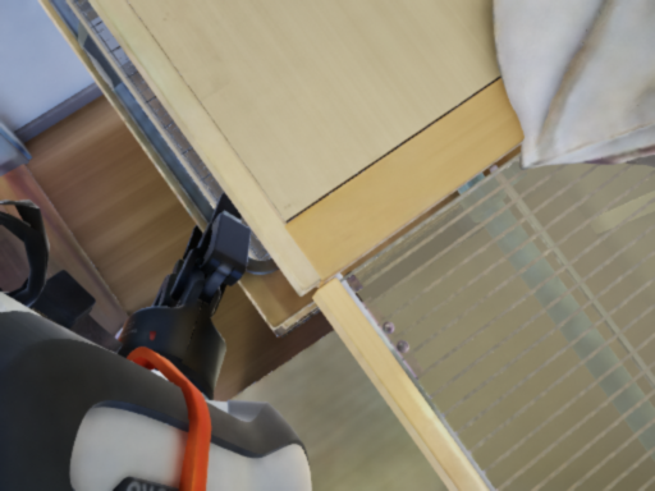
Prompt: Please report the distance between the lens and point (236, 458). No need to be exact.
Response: 0.29 m

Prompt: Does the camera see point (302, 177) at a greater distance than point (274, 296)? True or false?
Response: false

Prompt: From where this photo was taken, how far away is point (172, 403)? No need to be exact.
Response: 0.24 m

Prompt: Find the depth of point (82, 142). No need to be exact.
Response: 1.51 m

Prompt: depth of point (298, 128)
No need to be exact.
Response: 0.48 m

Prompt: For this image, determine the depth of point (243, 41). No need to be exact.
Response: 0.49 m

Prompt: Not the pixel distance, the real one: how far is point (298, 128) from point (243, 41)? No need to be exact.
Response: 0.07 m

